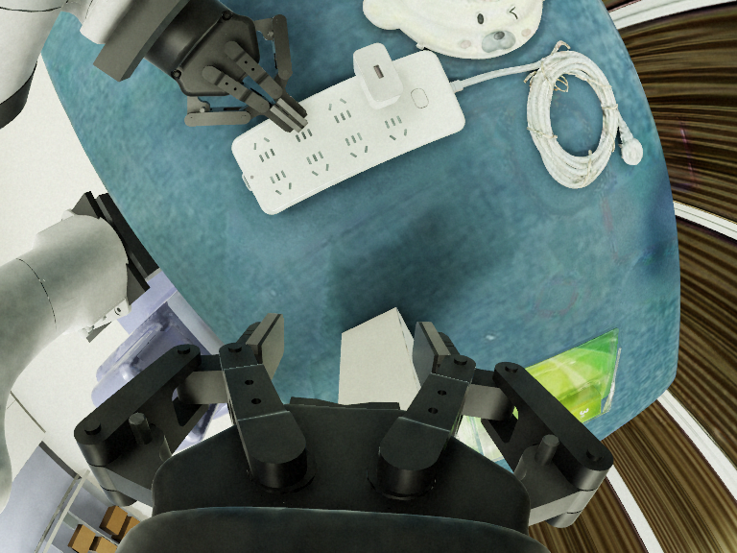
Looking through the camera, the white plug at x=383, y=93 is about 23.4 centimeters away.
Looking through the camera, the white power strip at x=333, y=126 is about 28.9 centimeters away.
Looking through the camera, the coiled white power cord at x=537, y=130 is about 30.2 centimeters away.
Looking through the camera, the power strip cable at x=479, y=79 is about 28.4 centimeters away.
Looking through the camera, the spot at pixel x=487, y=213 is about 35.6 centimeters away.
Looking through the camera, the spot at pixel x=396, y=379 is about 28.8 centimeters away.
